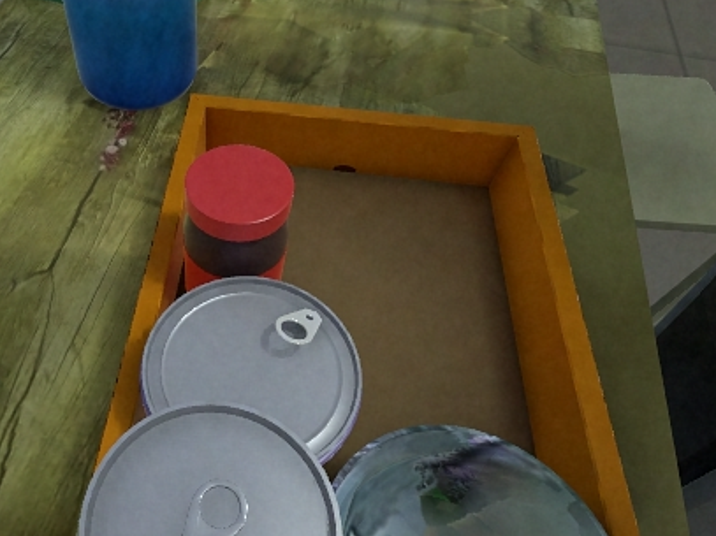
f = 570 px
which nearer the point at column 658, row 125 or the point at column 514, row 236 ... The point at column 514, row 236
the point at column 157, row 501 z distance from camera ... 117 millimeters
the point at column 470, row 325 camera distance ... 398 millimeters
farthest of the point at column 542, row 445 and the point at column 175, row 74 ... The point at column 175, row 74
